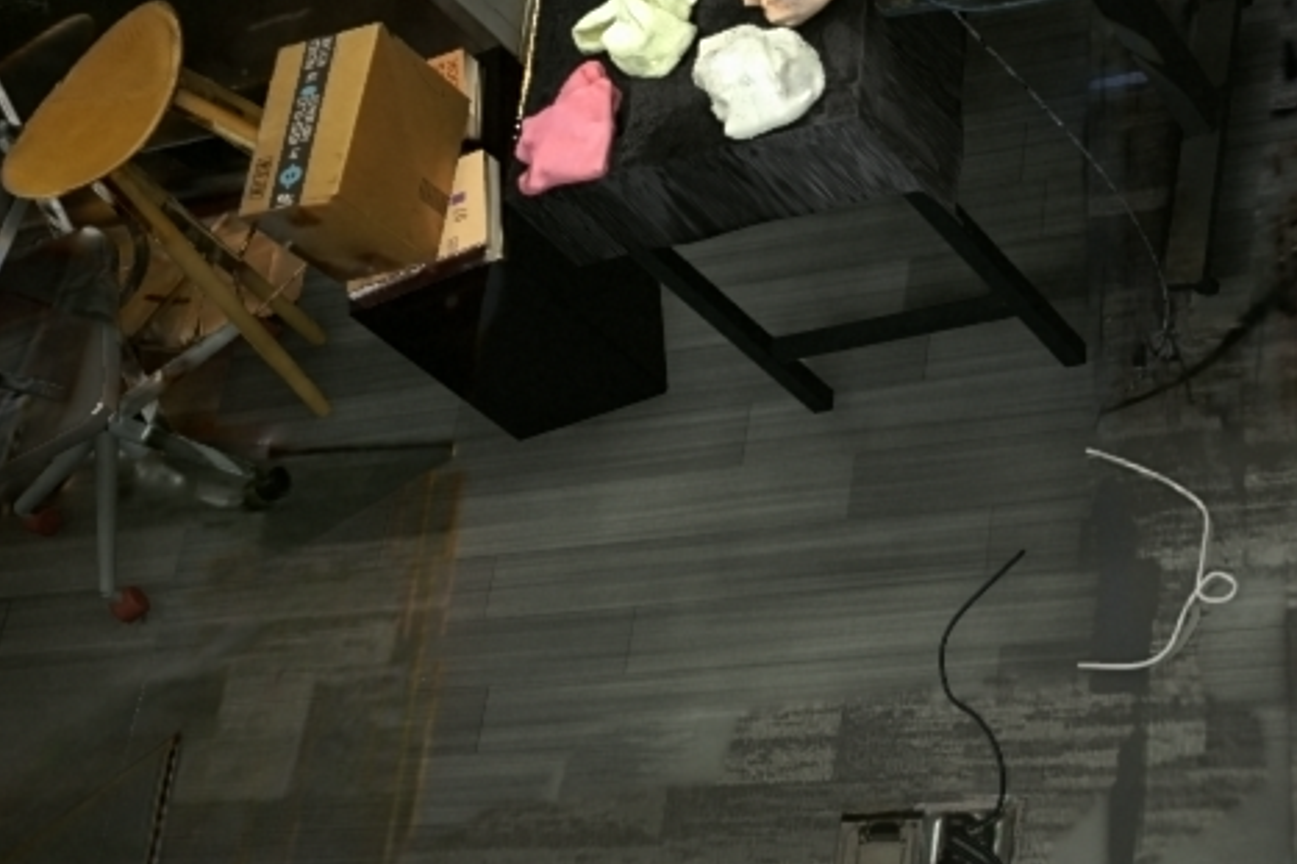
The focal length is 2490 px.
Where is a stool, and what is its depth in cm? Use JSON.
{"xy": [79, 115], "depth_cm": 445.4}
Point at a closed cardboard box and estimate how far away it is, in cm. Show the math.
Location: (384, 181)
Opposite edges: (329, 277), (385, 25)
Size in pixels = √((385 − 329)² + (277 − 25)²) = 258 px
Physical size ≈ 43.9 cm
Distance from the camera = focal length × physical size / size in pixels = 2490 × 43.9 / 258 = 423.7 cm
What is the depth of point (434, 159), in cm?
420.7
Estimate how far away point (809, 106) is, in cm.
352.3
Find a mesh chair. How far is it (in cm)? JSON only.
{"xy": [34, 381], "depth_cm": 448.8}
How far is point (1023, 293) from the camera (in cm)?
400.9
